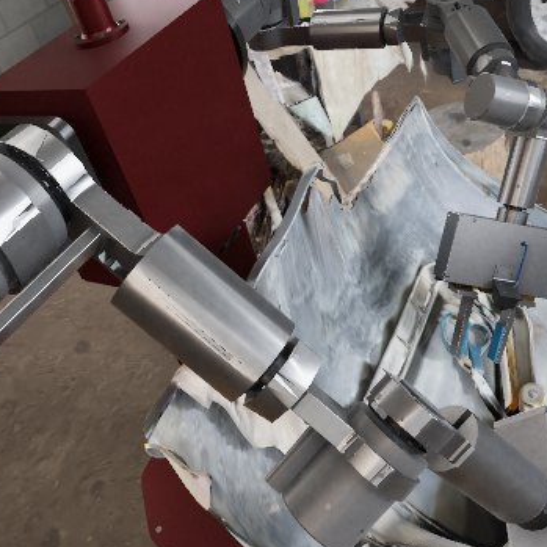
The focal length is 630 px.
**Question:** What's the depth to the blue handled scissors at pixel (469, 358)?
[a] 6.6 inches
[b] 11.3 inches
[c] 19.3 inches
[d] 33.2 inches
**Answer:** [d] 33.2 inches

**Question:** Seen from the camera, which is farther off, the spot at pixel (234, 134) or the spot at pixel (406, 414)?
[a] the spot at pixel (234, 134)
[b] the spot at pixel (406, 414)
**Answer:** [a] the spot at pixel (234, 134)

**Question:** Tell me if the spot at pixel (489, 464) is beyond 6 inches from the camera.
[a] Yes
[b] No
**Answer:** [a] Yes

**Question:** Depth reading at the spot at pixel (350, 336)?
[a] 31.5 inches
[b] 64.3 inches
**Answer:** [a] 31.5 inches

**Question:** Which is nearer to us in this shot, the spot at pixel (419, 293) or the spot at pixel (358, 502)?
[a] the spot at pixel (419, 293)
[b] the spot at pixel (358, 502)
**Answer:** [b] the spot at pixel (358, 502)

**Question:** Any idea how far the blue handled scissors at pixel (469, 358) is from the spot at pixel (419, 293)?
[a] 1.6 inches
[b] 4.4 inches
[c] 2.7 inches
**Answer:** [b] 4.4 inches

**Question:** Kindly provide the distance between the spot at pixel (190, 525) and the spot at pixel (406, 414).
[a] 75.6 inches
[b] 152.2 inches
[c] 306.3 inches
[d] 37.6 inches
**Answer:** [d] 37.6 inches

